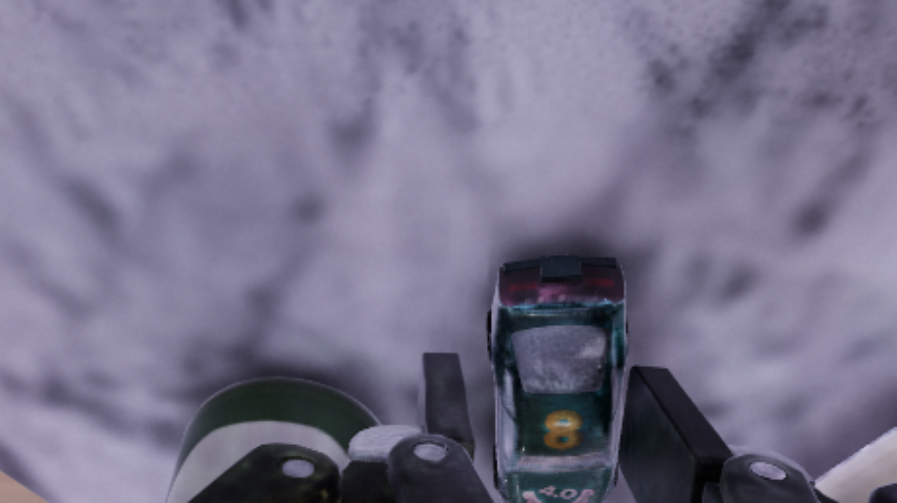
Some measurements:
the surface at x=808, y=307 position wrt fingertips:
Right by 54 millimeters, up by 17 millimeters and forward by 9 millimeters.
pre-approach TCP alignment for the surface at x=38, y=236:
Left by 99 millimeters and up by 31 millimeters.
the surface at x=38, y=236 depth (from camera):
171 millimeters.
